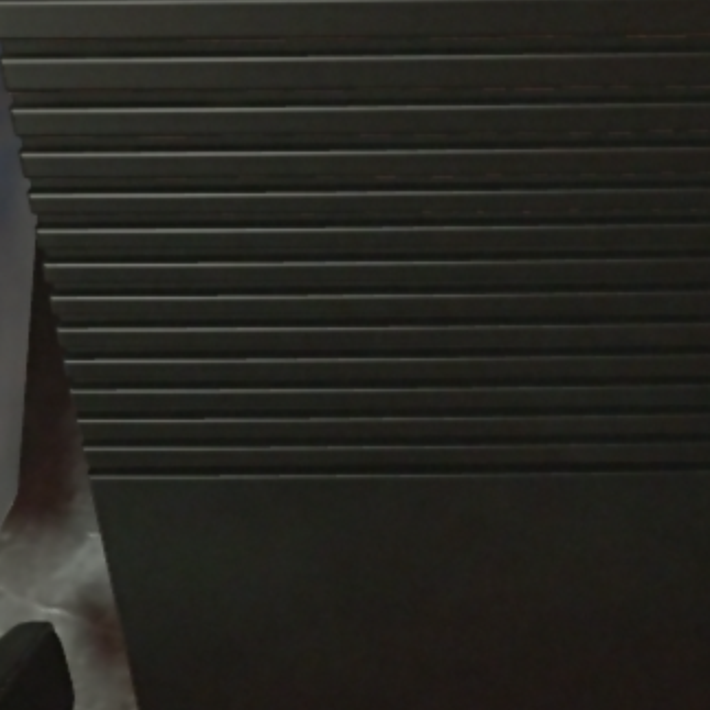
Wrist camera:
Give me the range from the camera to the black flat box located at <559, 502>. Answer in inches. Number only.
Answer: 3.8
Is it the case that point <453, 706> is closer to the camera than point <45, 627>?
Answer: yes
How far does the camera sit from point <462, 350> (inches)? Number only.
Answer: 3.6
